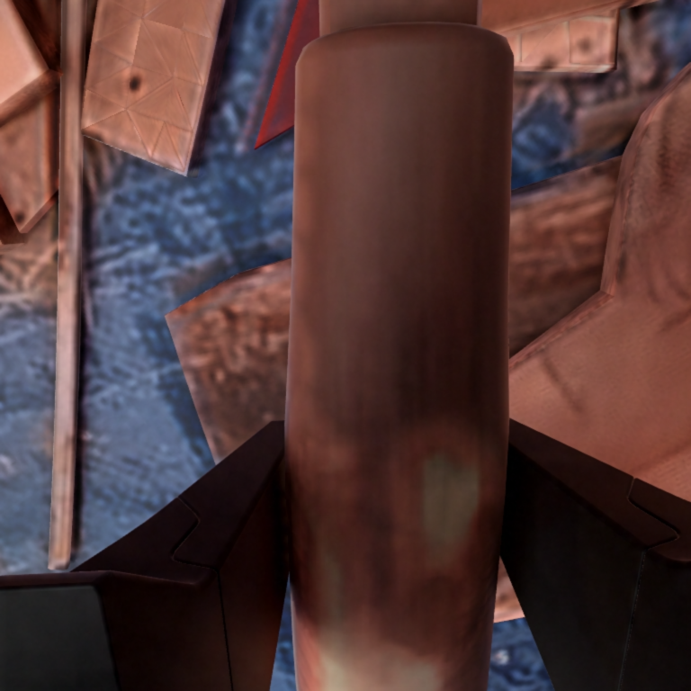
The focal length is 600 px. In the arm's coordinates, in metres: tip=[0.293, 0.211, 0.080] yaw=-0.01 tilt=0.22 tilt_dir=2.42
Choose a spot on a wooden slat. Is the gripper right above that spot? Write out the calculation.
Wooden slat: pixel (565, 49)
Going straight down, the gripper lands at: (391, 369)
Offset right in the picture ~ 0.043 m
Offset up in the picture ~ 0.080 m
Picture right, in the arm's axes = (cos(yaw), sin(yaw)) = (cos(-0.01), sin(-0.01)) = (1.000, -0.010)
Picture up, in the arm's axes = (-sin(yaw), cos(yaw)) = (0.010, 1.000)
Move = offset right * picture right + offset up * picture up = 0.043 * (1.000, -0.010) + 0.080 * (0.010, 1.000) = (0.044, 0.080) m
Goal = tip + move = (0.293, 0.211) + (0.044, 0.080) = (0.337, 0.291) m
Distance to move = sqrt(0.044**2 + 0.080**2) = 0.091 m
Lined up (within 0.02 m)? 0.091 >= 0.02, so no
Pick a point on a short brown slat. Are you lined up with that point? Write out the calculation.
Short brown slat: pixel (139, 44)
Going straight down, the gripper lands at: (391, 369)
Offset right in the picture ~ -0.067 m
Offset up in the picture ~ 0.087 m
Picture right, in the arm's axes = (cos(yaw), sin(yaw)) = (cos(-0.01), sin(-0.01)) = (1.000, -0.010)
Picture up, in the arm's axes = (-sin(yaw), cos(yaw)) = (0.010, 1.000)
Move = offset right * picture right + offset up * picture up = -0.067 * (1.000, -0.010) + 0.087 * (0.010, 1.000) = (-0.066, 0.088) m
Goal = tip + move = (0.293, 0.211) + (-0.066, 0.088) = (0.227, 0.299) m
Distance to move = sqrt((-0.066)**2 + 0.088**2) = 0.110 m
Lined up (within 0.02 m)? 0.110 >= 0.02, so no
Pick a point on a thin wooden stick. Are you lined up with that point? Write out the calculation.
Thin wooden stick: pixel (60, 545)
Going straight down, the gripper lands at: (391, 369)
Offset right in the picture ~ -0.111 m
Offset up in the picture ~ -0.064 m
Picture right, in the arm's axes = (cos(yaw), sin(yaw)) = (cos(-0.01), sin(-0.01)) = (1.000, -0.010)
Picture up, in the arm's axes = (-sin(yaw), cos(yaw)) = (0.010, 1.000)
Move = offset right * picture right + offset up * picture up = -0.111 * (1.000, -0.010) + (-0.064) * (0.010, 1.000) = (-0.112, -0.063) m
Goal = tip + move = (0.293, 0.211) + (-0.112, -0.063) = (0.181, 0.148) m
Distance to move = sqrt((-0.112)**2 + (-0.063)**2) = 0.129 m
Lined up (within 0.02 m)? 0.129 >= 0.02, so no
